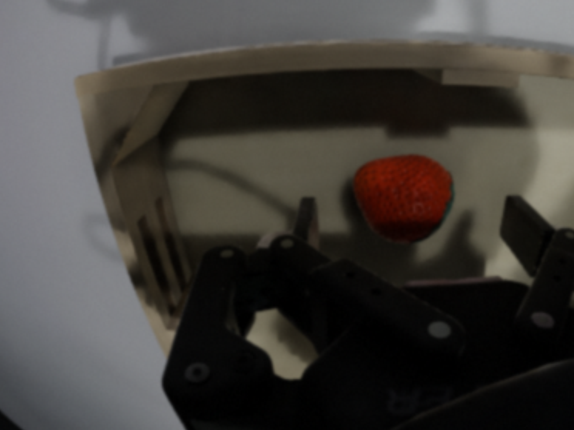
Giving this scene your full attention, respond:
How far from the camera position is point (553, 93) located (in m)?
0.144

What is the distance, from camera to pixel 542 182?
16.8 centimetres

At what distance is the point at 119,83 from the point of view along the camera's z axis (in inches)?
4.73

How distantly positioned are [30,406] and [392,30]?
2.102ft

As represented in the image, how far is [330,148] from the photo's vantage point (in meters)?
0.174

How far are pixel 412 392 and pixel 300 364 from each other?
207 mm

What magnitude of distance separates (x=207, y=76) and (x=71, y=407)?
1.536ft

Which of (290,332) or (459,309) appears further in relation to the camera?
(290,332)

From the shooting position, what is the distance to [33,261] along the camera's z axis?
248 millimetres

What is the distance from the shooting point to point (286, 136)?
0.174 metres

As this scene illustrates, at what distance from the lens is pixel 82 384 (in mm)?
333

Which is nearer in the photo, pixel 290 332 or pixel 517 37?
pixel 517 37

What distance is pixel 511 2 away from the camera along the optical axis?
13.1 centimetres

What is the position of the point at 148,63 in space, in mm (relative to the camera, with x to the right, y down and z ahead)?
(-50, -52, 116)

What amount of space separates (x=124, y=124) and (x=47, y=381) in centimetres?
40.0

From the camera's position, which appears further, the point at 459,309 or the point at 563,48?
the point at 563,48

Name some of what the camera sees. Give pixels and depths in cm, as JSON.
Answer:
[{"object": "red strawberry", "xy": [381, 191], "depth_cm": 14.6}]

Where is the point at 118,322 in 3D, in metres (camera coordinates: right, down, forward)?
(-0.137, 0.087, 0.266)
